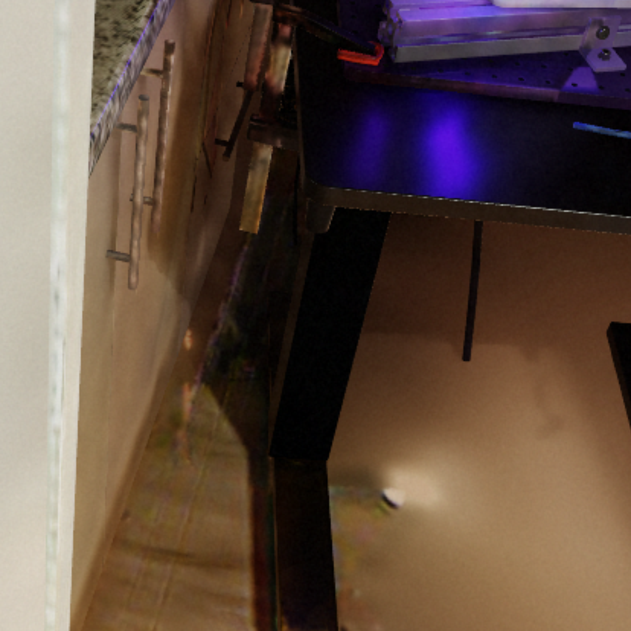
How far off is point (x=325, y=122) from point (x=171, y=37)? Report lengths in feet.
Approximately 0.8 ft
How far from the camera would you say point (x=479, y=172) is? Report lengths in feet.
Approximately 4.0 ft
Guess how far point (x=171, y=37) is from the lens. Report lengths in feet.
Approximately 4.6 ft
